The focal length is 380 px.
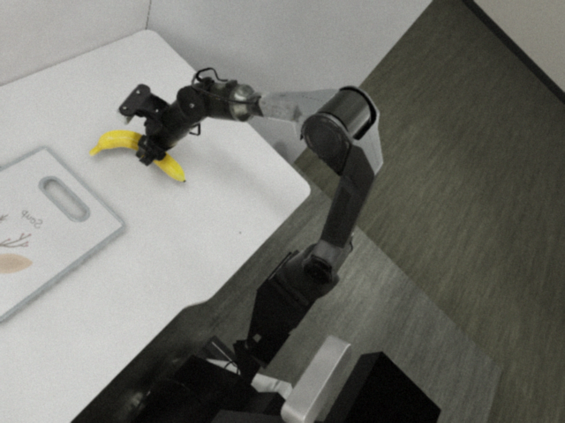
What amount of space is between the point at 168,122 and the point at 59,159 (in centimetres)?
24.3

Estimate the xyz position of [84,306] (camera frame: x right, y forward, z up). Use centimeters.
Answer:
(-34.2, 64.6, -16.4)

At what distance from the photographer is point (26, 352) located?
1.929 feet

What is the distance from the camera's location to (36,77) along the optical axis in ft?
2.554

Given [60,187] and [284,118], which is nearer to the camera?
[284,118]

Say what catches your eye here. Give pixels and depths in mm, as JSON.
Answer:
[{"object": "white cutting board", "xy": [48, 233], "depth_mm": 660}, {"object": "yellow banana", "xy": [103, 142], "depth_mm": 734}]

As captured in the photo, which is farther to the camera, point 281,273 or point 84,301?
point 281,273

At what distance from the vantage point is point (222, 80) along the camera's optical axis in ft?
1.909

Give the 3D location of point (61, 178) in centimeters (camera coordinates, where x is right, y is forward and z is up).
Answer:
(-41.7, 70.7, 6.2)

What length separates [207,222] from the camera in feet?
2.646

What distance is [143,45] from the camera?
0.928m

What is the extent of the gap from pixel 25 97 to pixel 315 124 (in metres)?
0.638

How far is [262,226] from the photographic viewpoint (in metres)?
0.858

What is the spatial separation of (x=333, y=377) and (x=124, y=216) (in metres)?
0.572

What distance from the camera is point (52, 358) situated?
23.57 inches

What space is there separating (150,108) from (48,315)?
0.389 m

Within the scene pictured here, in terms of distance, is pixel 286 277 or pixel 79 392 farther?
pixel 286 277

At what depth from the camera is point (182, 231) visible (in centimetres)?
77.4
